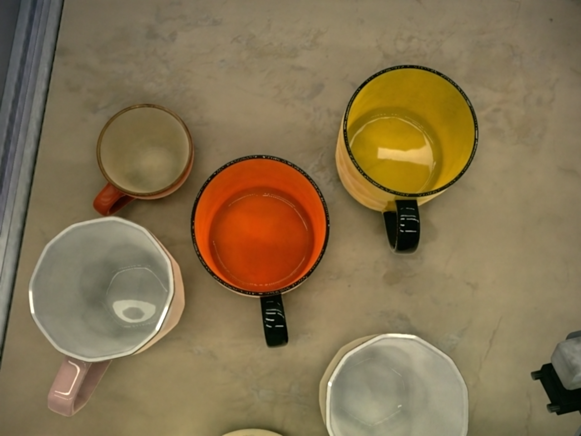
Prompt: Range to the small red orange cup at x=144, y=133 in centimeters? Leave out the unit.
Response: 51.6

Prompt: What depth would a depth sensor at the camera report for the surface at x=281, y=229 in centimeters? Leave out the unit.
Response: 51.9

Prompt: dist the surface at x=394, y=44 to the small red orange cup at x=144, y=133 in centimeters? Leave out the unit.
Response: 20.8

